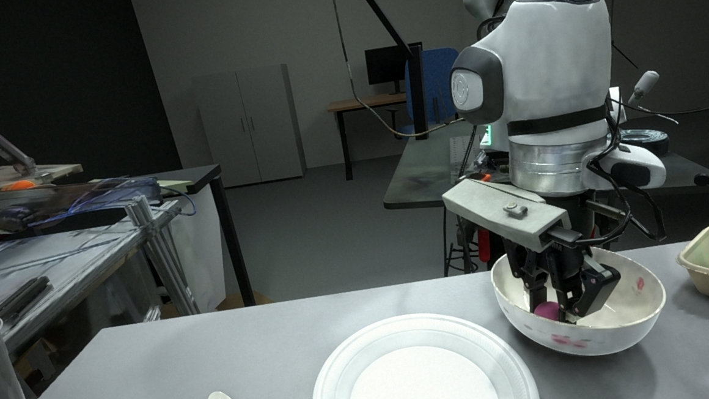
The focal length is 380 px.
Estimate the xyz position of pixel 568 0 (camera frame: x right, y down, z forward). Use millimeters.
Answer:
(176, -164, 309)

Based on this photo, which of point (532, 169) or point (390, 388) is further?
point (390, 388)

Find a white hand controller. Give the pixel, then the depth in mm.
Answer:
[647, 77], 1019 mm

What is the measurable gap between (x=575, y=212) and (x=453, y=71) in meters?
0.201

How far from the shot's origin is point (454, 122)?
830 mm

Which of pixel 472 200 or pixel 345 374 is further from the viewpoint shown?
pixel 345 374

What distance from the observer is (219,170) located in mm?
1630

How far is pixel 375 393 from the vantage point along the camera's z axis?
1.376 feet

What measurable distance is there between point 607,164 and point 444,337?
0.268m

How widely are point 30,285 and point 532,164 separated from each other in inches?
34.05

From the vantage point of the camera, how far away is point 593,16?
0.307 metres

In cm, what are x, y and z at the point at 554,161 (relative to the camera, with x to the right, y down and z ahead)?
(18.4, -3.5, 34.7)

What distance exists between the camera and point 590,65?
1.033 feet

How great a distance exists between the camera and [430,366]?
0.442 m

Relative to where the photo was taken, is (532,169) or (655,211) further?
(532,169)

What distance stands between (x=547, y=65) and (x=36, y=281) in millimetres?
900

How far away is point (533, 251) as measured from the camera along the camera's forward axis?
0.425 metres

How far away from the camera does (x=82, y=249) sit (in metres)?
1.034
